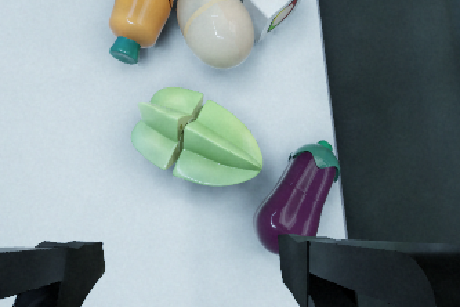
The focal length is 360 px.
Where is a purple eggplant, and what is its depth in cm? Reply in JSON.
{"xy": [290, 213], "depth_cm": 20.5}
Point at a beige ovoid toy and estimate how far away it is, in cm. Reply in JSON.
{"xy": [230, 21], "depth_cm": 21.0}
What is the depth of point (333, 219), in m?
0.236
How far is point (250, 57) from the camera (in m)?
0.253
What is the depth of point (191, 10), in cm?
21.8
